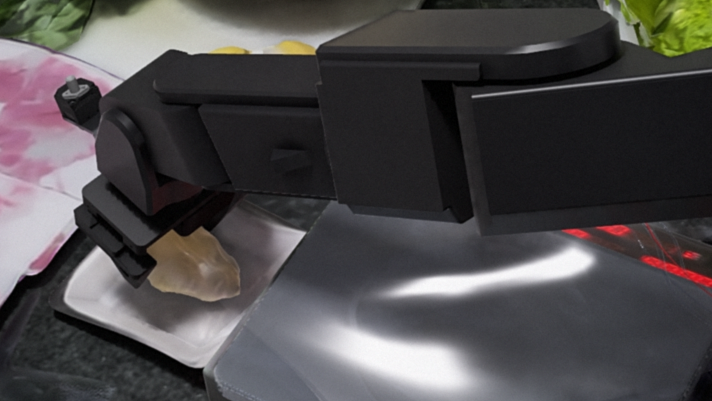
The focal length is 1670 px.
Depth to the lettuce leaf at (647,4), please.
Estimated at 48.9in.
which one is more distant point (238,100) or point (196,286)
That would be point (196,286).
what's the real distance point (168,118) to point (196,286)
Close to 8.6in.
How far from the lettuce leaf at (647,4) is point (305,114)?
Around 15.4in, point to point.
